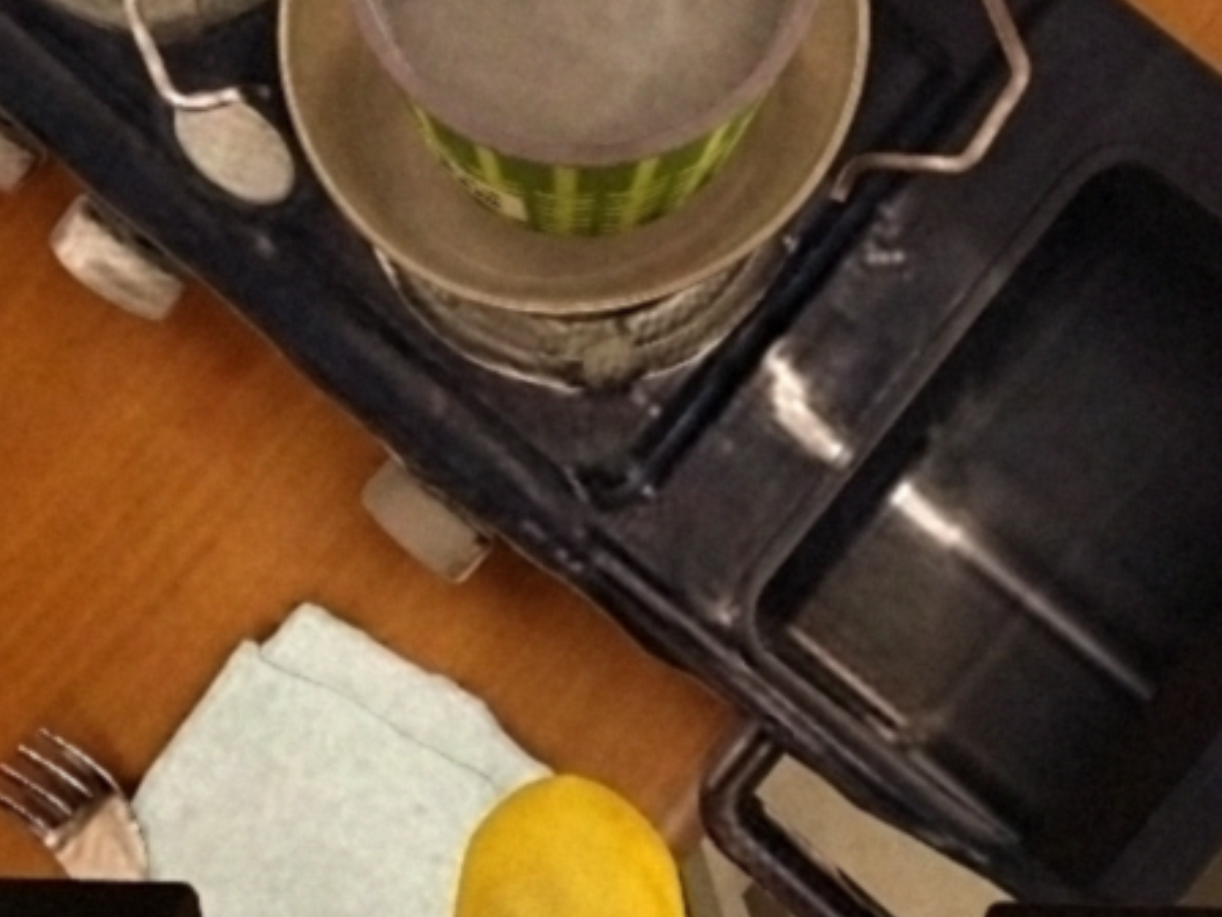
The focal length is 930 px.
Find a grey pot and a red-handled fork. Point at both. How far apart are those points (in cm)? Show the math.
Grey pot: at (375, 184), depth ≈ 17.2 cm
Red-handled fork: at (85, 844), depth ≈ 21.6 cm
Gap across the image ≈ 16.4 cm
Depth gap = 21.6 - 17.2 = 4.4 cm
Total distance = sqrt(gap across the image^2 + depth gap^2) = sqrt(16.4^2 + 4.4^2) = 17.0 cm
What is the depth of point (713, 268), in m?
0.140
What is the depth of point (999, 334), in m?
0.203
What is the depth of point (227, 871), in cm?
21.1
